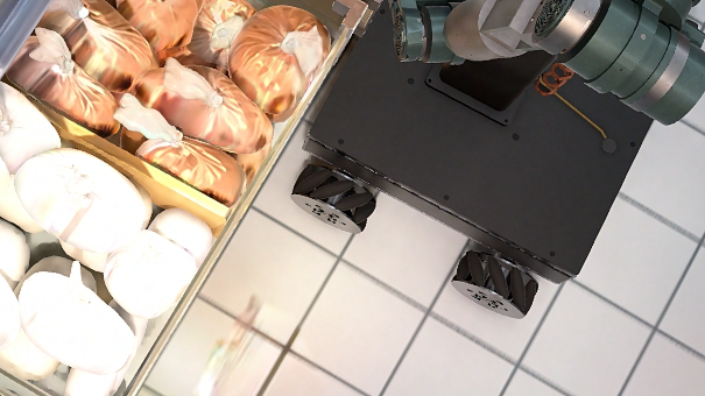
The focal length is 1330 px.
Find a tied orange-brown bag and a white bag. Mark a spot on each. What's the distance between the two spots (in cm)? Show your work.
Tied orange-brown bag: pixel (167, 19), depth: about 182.4 cm
White bag: pixel (141, 280), depth: about 173.5 cm
Difference in the image plane: about 35.5 cm
Depth difference = 182.4 - 173.5 = 8.9 cm
Total distance = sqrt(difference in the image plane^2 + depth difference^2) = sqrt(35.5^2 + 8.9^2) = 36.6 cm
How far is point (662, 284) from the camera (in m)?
2.712
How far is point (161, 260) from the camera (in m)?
1.758
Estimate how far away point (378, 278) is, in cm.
266.6
